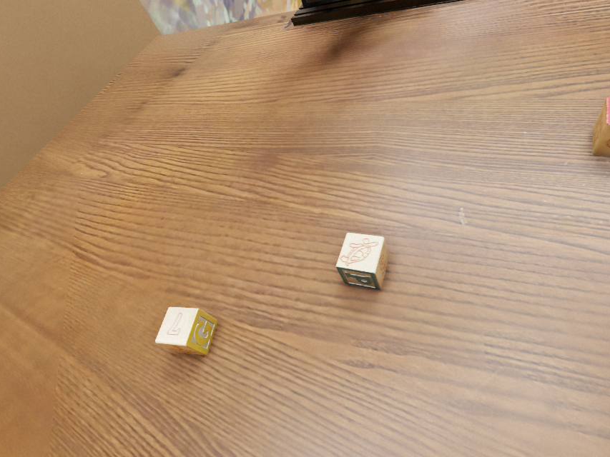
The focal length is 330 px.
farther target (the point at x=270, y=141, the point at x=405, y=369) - The point at x=270, y=141
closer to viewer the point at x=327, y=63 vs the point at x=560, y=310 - The point at x=560, y=310
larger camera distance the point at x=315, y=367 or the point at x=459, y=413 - The point at x=315, y=367
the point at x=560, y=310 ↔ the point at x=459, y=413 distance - 9.0 centimeters
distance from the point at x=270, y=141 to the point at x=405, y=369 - 29.4 centimeters
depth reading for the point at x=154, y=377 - 27.3 centimeters
